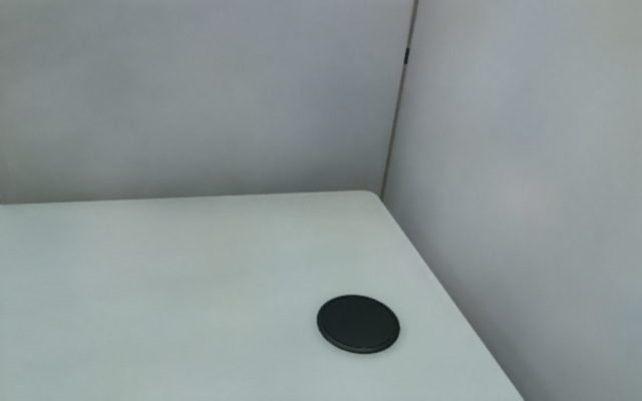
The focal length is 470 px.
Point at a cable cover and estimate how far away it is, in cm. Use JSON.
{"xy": [357, 322], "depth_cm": 33.0}
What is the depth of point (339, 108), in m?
0.516
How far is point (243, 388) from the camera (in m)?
0.278
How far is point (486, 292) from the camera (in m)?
0.396
